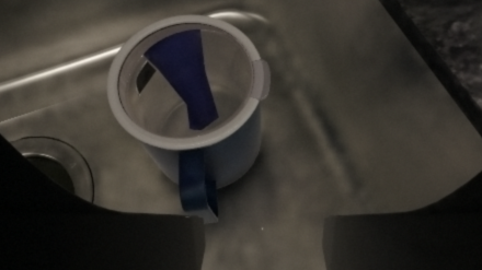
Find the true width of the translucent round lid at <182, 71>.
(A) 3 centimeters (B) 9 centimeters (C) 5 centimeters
B
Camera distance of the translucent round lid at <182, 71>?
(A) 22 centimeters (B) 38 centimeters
A
